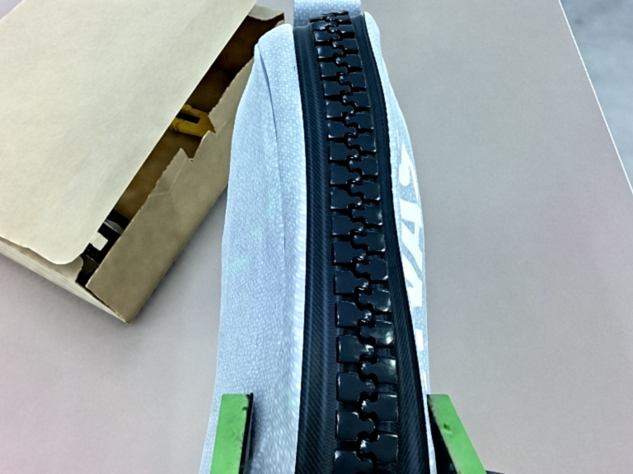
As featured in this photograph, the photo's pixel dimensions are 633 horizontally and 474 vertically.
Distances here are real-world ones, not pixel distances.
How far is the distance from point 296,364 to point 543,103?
0.410 metres

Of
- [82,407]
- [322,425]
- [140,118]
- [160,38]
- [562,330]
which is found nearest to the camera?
[322,425]

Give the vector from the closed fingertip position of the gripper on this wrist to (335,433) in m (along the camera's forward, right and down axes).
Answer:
(-0.036, -0.001, -0.010)

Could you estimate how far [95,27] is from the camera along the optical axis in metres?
0.315

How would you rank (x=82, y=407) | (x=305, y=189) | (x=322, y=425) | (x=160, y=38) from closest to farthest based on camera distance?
(x=322, y=425) < (x=305, y=189) < (x=160, y=38) < (x=82, y=407)

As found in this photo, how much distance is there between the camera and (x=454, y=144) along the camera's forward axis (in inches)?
15.88

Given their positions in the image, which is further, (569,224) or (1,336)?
(569,224)

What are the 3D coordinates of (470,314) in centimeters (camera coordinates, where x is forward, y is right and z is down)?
(33.7, 10.9, 5.6)

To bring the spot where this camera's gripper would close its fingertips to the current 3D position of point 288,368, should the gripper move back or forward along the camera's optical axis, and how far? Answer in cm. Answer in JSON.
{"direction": "back", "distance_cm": 3.1}

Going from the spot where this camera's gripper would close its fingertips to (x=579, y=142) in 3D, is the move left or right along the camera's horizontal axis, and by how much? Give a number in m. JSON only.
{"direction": "right", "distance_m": 0.219}

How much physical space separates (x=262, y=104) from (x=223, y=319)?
8.3 centimetres

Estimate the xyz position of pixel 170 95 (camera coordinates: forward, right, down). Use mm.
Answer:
(252, -81, -78)

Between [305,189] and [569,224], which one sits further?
[569,224]

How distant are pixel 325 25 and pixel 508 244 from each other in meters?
0.260

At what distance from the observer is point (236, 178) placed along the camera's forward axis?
18.6cm

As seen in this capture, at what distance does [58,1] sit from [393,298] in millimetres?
361

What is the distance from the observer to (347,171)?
5.18 inches

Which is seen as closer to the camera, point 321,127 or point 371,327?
point 371,327

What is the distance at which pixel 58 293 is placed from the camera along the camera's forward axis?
0.330m

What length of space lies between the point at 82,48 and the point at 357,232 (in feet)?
0.909

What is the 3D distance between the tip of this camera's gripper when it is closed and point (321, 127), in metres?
0.086

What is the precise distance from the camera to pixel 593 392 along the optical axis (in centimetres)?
31.8

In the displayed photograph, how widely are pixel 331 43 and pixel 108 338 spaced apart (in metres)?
0.259

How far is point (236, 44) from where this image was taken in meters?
0.394

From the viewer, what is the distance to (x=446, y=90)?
430mm

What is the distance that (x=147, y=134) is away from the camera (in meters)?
0.244

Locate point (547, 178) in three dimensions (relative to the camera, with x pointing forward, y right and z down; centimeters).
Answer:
(39.2, 18.9, -4.8)
